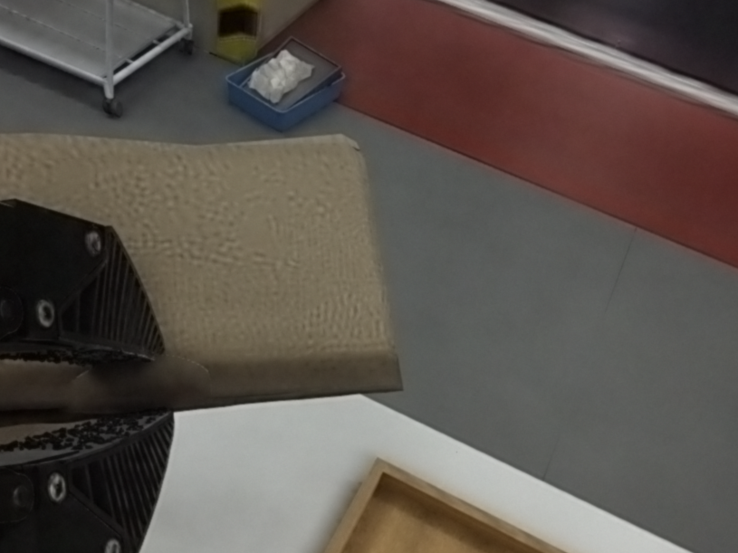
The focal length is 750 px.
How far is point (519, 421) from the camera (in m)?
1.582
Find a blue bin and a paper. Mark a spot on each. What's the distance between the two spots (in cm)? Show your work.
Blue bin: at (253, 108), depth ≈ 206.6 cm
Paper: at (275, 93), depth ≈ 206.5 cm
Gap across the image ≈ 7.1 cm
Depth gap = 206.6 - 206.5 = 0.1 cm
Distance = √(gap across the image² + depth gap²) = √(7.1² + 0.1²) = 7.1 cm
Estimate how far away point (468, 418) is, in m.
1.566
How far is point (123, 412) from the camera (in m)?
0.202
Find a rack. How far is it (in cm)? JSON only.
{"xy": [109, 28], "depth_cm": 183.5}
